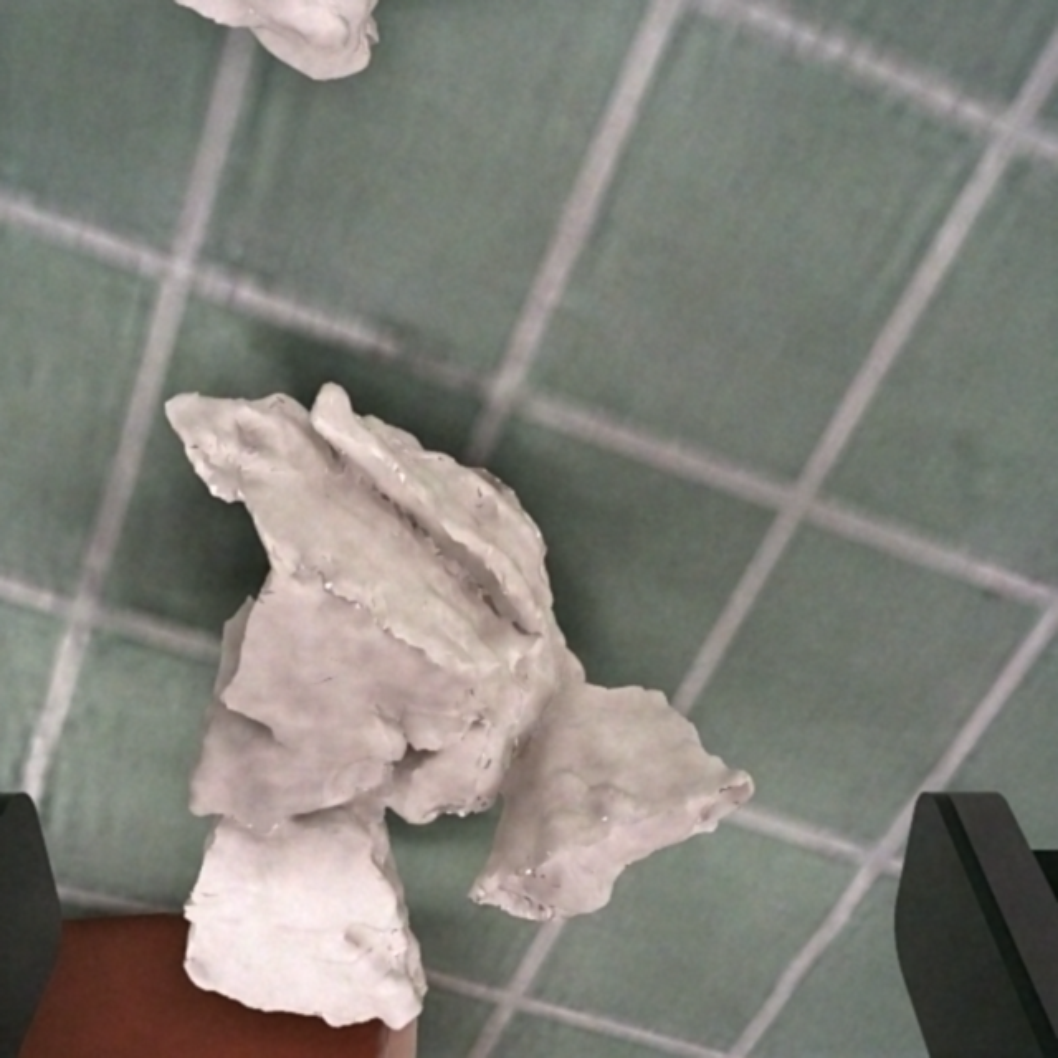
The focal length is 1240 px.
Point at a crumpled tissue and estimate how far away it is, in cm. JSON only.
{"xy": [359, 524], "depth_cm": 12.6}
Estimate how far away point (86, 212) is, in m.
0.133
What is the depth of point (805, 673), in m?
0.164
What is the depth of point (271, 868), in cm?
13.6
